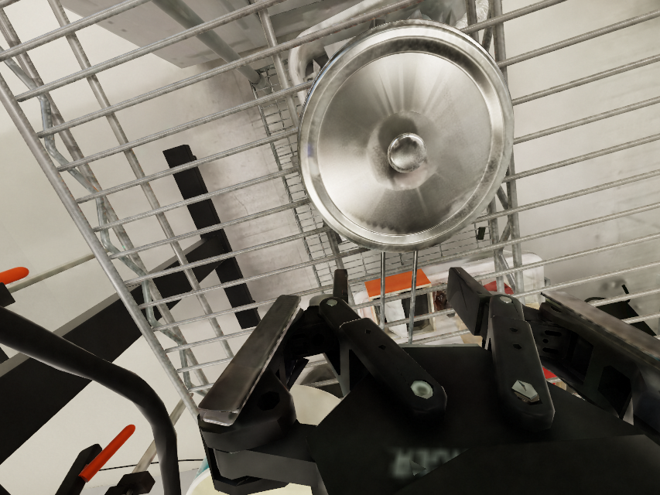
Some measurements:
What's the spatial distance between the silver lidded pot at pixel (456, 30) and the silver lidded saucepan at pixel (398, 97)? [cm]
3.3
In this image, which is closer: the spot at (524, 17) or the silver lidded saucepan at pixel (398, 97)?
silver lidded saucepan at pixel (398, 97)
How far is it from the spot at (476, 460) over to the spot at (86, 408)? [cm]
179.1
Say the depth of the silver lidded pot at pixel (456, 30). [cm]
11.0
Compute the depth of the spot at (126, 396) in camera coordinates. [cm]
6.8
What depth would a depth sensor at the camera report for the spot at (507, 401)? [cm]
6.6
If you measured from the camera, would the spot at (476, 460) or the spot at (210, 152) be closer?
spot at (476, 460)
